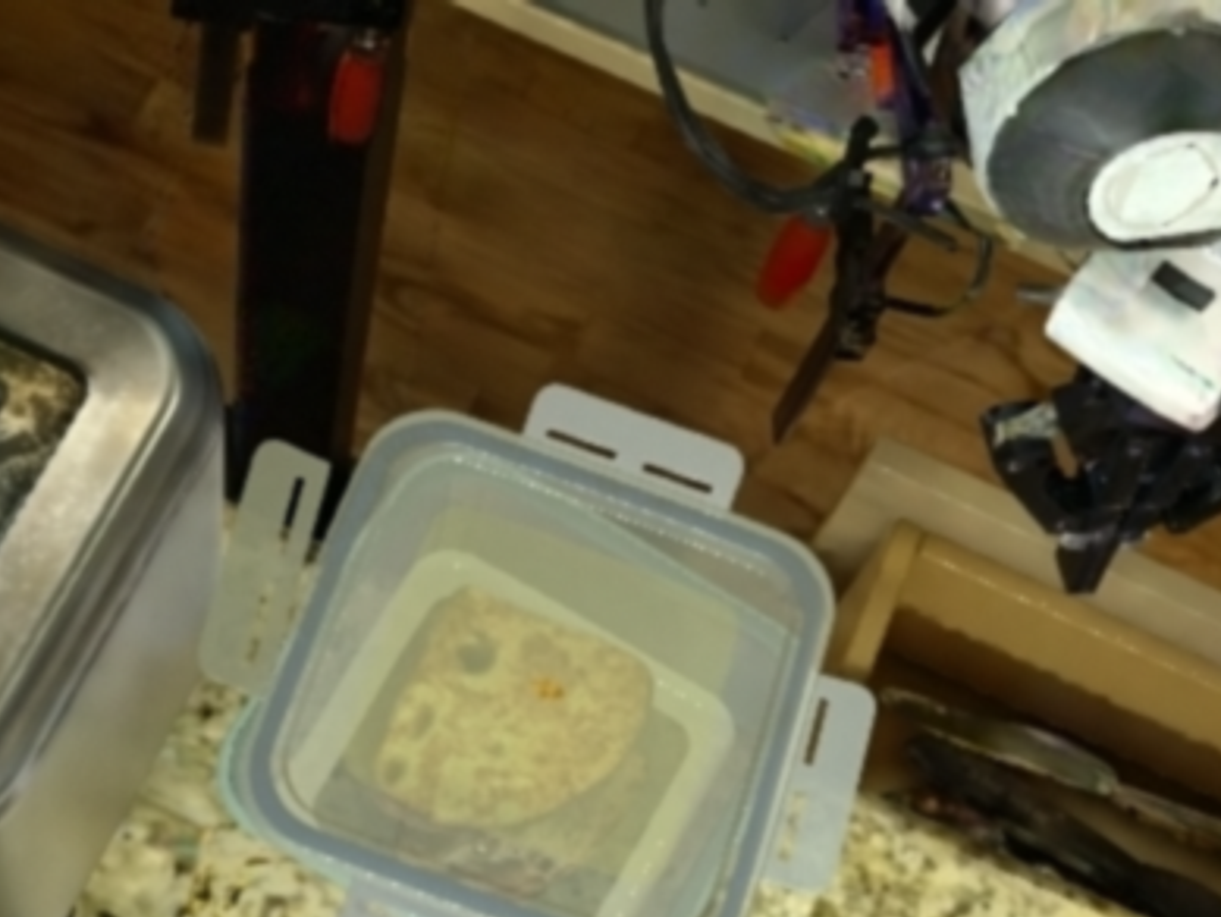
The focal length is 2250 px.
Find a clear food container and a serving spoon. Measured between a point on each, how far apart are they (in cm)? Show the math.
Clear food container: pixel (657, 846), depth ≈ 75.7 cm
Serving spoon: pixel (1049, 830), depth ≈ 102.4 cm
Offset in the image plane ≈ 17.7 cm
Depth offset = 102.4 − 75.7 = 26.7 cm
Straight-line distance = √(offset in the image plane² + depth offset²) = √(17.7² + 26.7²) = 32.0 cm
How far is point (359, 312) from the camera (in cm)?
146.5
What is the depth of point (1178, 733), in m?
1.03
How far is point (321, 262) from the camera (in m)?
1.38
